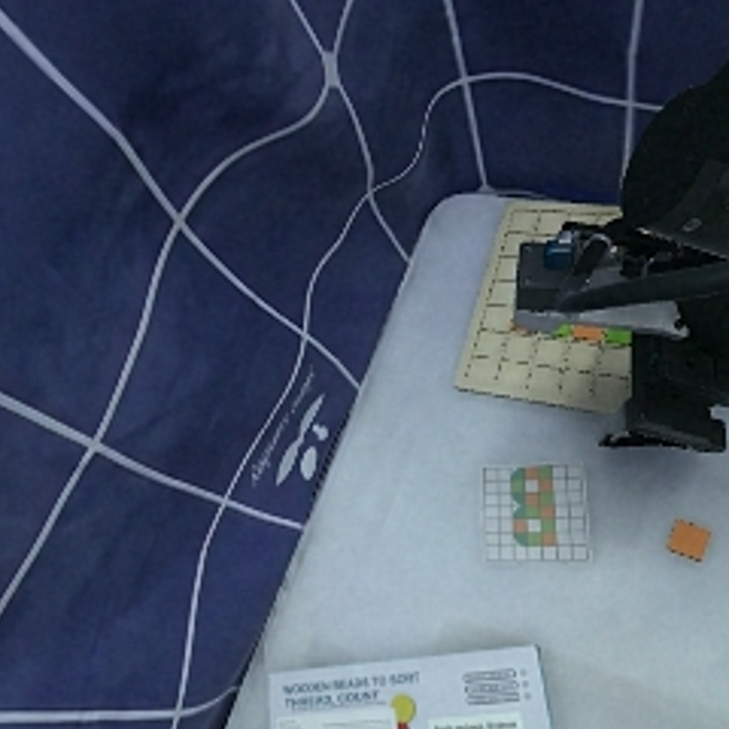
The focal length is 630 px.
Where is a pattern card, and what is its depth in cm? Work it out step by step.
Position in the image: (527, 527)
Edge pixels: (479, 511), (586, 511)
Apparent size = 586 - 479 = 107 px
True size ≈ 8.9 cm
Depth = focal length · true size / apparent size = 630 · 8.9 / 107 = 52.4 cm
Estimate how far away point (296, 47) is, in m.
0.377
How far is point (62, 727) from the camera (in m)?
0.368
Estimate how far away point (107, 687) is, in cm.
39.5
